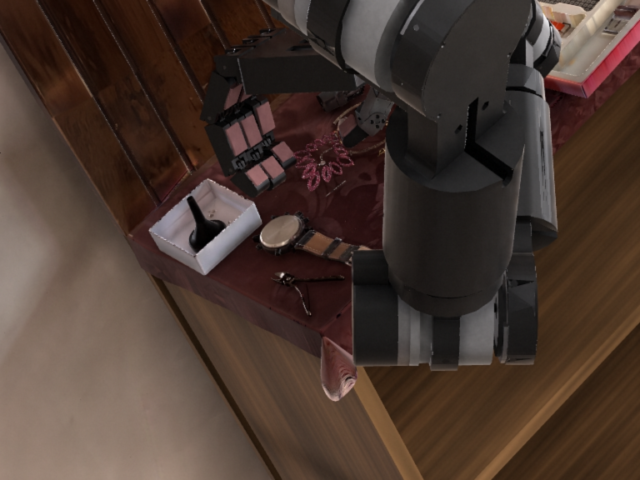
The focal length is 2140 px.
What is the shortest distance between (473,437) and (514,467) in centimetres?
41.8

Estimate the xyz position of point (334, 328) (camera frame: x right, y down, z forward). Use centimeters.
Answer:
(1.4, 8.6, 208.6)

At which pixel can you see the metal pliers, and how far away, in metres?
[284, 280], 2.143 metres

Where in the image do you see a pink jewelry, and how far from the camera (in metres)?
(311,188), 2.212 metres

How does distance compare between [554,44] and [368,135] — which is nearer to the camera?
[554,44]

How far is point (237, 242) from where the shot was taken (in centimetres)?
221.9

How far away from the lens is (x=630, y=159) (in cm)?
260.1

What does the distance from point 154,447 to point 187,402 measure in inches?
2.51

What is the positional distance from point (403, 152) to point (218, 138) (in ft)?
1.834

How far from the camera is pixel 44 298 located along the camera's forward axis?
2.301 meters

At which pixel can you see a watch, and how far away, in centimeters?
(273, 235), 218.7 centimeters

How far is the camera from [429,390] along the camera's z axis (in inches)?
96.29

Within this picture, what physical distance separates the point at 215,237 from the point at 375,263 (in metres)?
0.450

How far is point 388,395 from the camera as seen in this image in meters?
2.465

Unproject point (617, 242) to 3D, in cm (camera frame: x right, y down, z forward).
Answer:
(34.7, 0.2, 250.5)

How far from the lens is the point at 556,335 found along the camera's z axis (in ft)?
7.979

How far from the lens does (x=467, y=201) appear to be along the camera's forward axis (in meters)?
1.624

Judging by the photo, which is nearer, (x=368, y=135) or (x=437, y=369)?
(x=437, y=369)

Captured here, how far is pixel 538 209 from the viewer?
184.6 centimetres

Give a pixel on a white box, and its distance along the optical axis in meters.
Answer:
(217, 198), 2.290 meters
